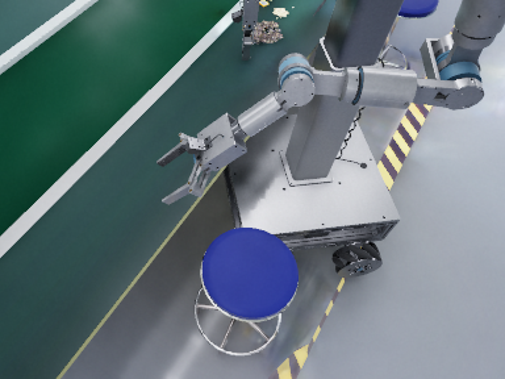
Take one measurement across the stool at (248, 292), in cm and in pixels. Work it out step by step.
True span ≈ 26.3 cm
Edges: (202, 285), (291, 300)
Span in the image = √((291 − 202)² + (300 − 285)²) = 90 px
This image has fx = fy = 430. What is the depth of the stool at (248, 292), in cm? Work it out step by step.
Depth = focal length × true span ÷ span in the image = 430 × 26.3 ÷ 90 = 125.7 cm
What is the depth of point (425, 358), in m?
1.631
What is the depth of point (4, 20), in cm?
151.0
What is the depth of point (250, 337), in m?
1.672
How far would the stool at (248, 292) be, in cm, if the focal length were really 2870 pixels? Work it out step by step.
Depth = focal length × true span ÷ span in the image = 2870 × 26.3 ÷ 90 = 838.7 cm
